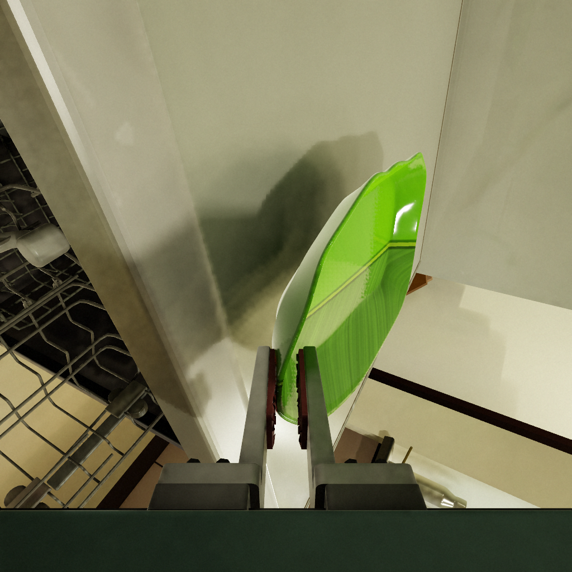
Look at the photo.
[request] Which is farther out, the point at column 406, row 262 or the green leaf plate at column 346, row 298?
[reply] point at column 406, row 262
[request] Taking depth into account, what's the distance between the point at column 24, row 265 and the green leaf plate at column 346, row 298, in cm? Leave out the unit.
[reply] 35.7
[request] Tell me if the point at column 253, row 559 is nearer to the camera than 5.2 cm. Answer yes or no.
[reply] no
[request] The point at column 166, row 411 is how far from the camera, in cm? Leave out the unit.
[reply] 20.9
